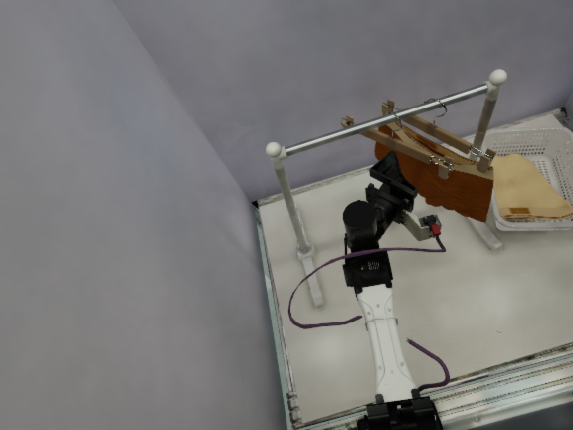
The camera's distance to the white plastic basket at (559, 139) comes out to 100.8 cm.
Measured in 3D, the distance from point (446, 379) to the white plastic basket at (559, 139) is 94.9 cm.
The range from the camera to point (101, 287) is 43.1 cm.
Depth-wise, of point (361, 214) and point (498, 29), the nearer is point (361, 214).
